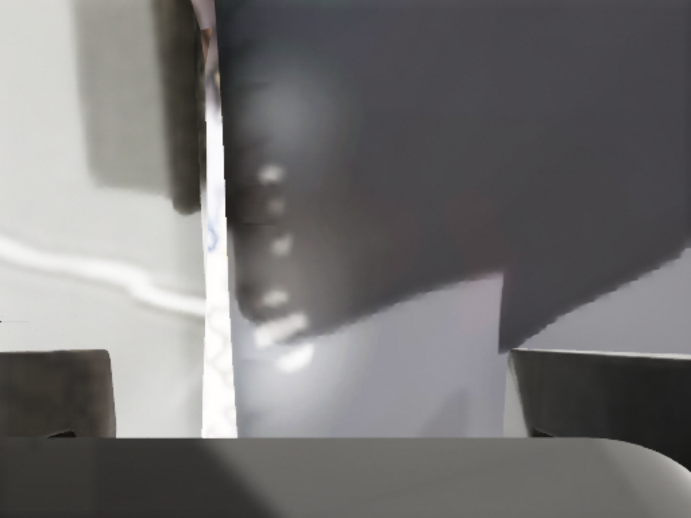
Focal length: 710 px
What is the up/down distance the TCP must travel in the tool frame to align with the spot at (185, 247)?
0.011 m up.
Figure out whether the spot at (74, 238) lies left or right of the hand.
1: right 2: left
2
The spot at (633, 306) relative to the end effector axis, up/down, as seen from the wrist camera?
0.007 m up.
